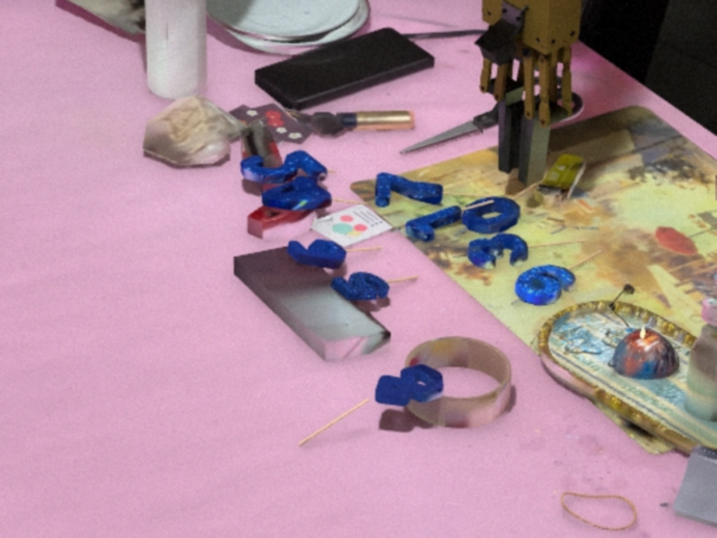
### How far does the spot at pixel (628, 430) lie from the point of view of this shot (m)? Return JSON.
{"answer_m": 2.15}

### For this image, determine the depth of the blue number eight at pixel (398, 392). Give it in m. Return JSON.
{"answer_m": 2.12}

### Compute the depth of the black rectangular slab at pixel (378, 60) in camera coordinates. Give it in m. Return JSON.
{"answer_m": 2.62}

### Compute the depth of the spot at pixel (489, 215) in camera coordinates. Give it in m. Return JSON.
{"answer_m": 2.41}

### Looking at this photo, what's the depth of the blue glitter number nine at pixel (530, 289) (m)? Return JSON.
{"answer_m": 2.29}

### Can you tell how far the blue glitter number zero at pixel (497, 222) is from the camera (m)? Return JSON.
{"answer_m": 2.38}

